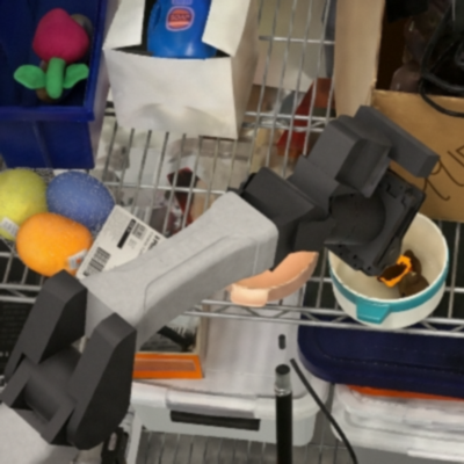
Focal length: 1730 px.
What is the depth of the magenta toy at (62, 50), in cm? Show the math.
Real size ≈ 8.2 cm
Edge pixels: (45, 87), (76, 22)
Apparent size = √((76 - 45)² + (87 - 22)²) = 72 px
Distance = focal length · real size / apparent size = 1730 · 8.2 / 72 = 197.0 cm
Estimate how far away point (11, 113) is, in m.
1.826
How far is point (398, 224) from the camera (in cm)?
169.0
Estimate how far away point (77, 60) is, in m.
1.959
